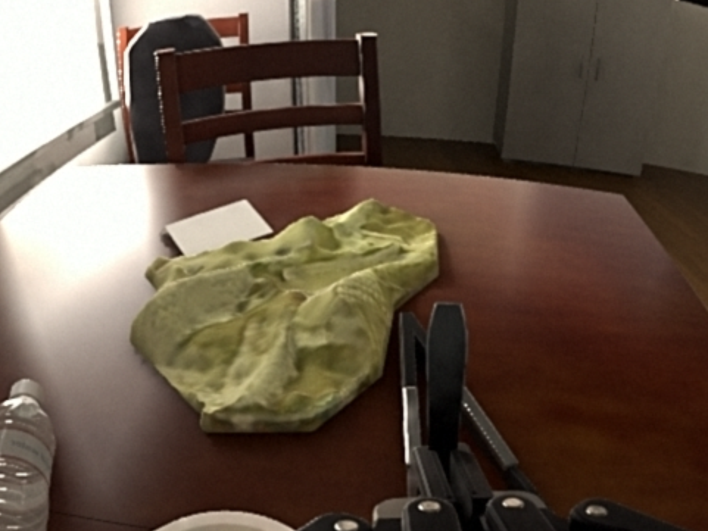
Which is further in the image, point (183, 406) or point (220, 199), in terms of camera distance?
point (220, 199)

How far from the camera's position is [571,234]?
758 millimetres

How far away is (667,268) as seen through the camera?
2.256 feet

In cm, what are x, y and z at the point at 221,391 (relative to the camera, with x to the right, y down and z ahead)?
(-11.0, 10.3, 46.1)

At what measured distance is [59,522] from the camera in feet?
1.130

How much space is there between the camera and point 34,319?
0.574m

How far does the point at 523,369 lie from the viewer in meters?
0.499

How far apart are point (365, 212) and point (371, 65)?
1.539 ft

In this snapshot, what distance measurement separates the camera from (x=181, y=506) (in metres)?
0.364

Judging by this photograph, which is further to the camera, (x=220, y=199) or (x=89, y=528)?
(x=220, y=199)

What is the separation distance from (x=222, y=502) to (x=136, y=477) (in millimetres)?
74

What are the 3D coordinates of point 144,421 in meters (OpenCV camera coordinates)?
(-0.173, 0.123, 0.439)

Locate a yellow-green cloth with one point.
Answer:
[327,314]

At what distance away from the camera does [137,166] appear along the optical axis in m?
1.011

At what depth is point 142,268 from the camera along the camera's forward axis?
666 mm

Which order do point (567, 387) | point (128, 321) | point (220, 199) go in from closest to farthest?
point (567, 387), point (128, 321), point (220, 199)

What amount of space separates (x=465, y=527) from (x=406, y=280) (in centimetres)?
49.3

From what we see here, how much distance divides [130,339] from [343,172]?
0.508 metres
